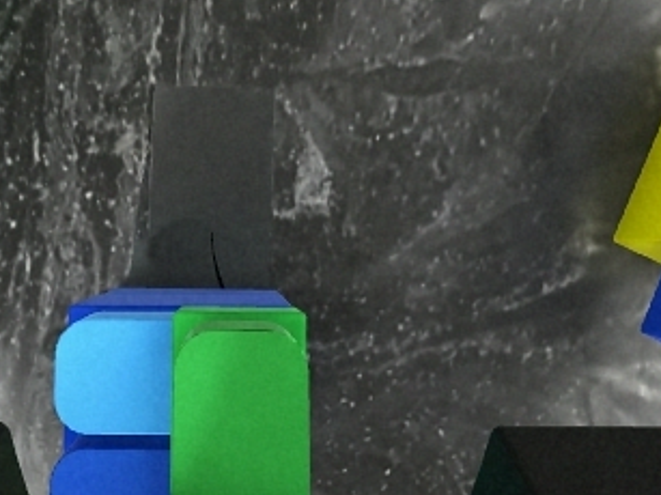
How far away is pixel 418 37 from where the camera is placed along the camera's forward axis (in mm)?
278

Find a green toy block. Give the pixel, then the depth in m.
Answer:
(240, 405), 0.144 m

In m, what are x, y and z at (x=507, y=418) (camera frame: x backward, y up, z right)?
(-0.285, -0.063, 0.064)

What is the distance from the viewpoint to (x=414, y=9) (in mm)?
278

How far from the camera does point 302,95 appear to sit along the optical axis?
0.27 metres

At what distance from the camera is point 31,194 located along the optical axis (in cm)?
25.7

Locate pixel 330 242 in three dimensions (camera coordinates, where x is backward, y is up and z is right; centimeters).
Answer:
(-27.5, 0.3, -0.1)

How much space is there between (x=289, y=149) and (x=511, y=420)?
0.13 m

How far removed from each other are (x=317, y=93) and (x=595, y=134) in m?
0.11

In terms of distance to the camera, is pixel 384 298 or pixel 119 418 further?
pixel 384 298

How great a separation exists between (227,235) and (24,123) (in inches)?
3.61

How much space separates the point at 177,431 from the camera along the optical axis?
0.14 m

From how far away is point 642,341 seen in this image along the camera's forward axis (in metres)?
0.29

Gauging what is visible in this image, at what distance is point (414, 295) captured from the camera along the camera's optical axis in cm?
28.0

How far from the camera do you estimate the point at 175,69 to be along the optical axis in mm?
264

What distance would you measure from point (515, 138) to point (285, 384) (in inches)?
6.92
